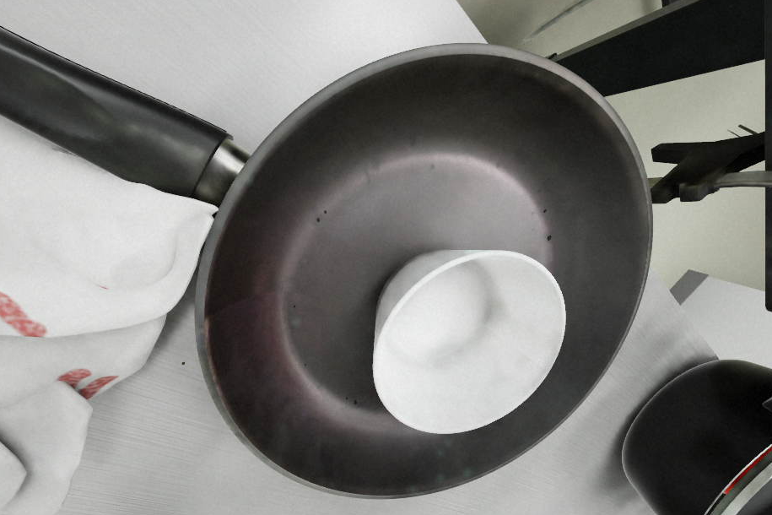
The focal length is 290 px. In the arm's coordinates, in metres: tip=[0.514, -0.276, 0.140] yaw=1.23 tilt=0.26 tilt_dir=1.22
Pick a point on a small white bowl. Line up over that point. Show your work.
Small white bowl: at (437, 318)
Going straight down, the gripper lands at: (339, 322)
Gap right in the image ≈ 0.079 m
Gap up in the image ≈ -0.005 m
Image right, in the arm's axes = (cos(yaw), sin(yaw)) = (cos(1.23), sin(1.23)) = (0.334, 0.942)
Image up, in the arm's axes = (-sin(yaw), cos(yaw)) = (-0.942, 0.334)
Move = gap right × image right + gap up × image up = 0.079 × (0.334, 0.942) + (-0.005) × (-0.942, 0.334) = (0.031, 0.073) m
Target = tip + move = (0.514, -0.276) + (0.031, 0.073) = (0.545, -0.203) m
Length of the move = √(0.031² + 0.073²) = 0.079 m
Lined up before moving (within 0.02 m)? 0.079 ≥ 0.02, so no
